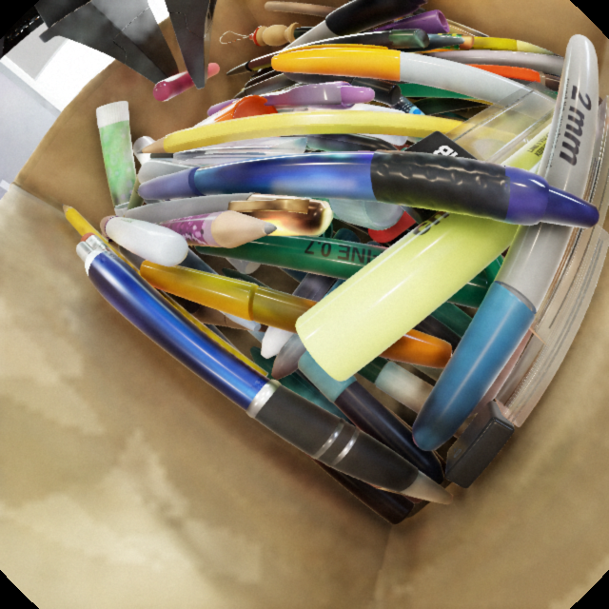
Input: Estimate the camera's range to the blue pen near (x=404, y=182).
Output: 4.2 cm.
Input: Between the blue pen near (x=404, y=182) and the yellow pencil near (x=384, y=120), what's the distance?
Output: 4.2 cm.
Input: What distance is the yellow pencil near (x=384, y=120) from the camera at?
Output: 6.7 cm.
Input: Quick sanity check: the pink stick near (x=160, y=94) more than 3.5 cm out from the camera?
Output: Yes.
